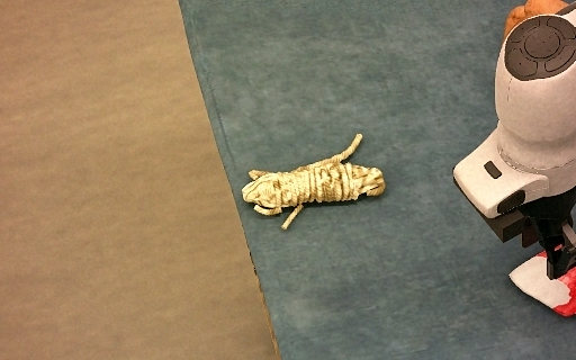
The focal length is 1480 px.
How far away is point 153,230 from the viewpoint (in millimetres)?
2704

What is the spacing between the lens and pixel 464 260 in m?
1.70

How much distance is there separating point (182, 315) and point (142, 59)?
0.65m

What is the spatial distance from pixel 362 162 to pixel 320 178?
8.5 cm

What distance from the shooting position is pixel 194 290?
2.61m

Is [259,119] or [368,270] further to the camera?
[259,119]

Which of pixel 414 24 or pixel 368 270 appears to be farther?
pixel 414 24

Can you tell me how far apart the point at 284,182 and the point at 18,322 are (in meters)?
1.00

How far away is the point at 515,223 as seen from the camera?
4.711 ft

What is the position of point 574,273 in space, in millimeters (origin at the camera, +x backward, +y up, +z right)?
(-1654, -105, 321)

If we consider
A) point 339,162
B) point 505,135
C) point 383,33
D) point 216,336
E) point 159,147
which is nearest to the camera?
point 505,135

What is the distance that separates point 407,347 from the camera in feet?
5.32

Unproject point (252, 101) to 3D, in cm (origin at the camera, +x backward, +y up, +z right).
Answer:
(-187.5, 9.9, -4.5)

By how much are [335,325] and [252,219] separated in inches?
7.18

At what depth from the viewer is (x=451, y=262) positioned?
1.69 m

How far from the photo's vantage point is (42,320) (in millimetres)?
2583

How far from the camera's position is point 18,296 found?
261.9cm

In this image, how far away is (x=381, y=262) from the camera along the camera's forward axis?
1.70 meters

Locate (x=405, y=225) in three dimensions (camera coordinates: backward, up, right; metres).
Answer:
(-1.733, -0.053, 0.138)

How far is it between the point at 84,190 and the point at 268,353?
0.51m

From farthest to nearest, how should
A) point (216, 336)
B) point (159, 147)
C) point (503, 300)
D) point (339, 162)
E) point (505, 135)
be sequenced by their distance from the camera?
point (159, 147) → point (216, 336) → point (339, 162) → point (503, 300) → point (505, 135)

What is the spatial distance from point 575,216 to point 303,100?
0.38 m

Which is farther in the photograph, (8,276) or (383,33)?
(8,276)
